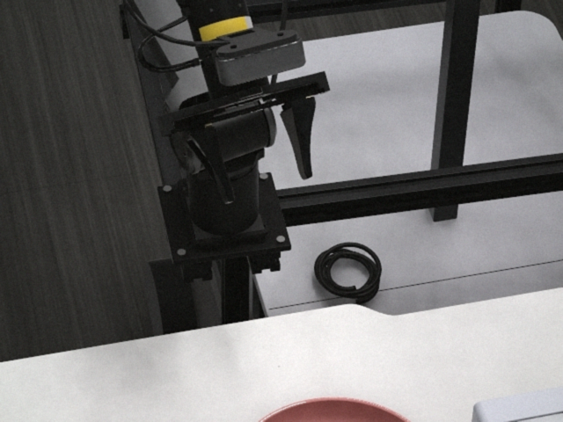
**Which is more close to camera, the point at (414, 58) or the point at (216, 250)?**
The point at (216, 250).

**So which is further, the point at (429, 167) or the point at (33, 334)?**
The point at (33, 334).

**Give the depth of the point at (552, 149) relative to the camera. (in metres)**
2.55m.

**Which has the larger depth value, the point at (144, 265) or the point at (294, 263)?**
The point at (144, 265).

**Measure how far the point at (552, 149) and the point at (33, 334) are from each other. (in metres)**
0.90m.

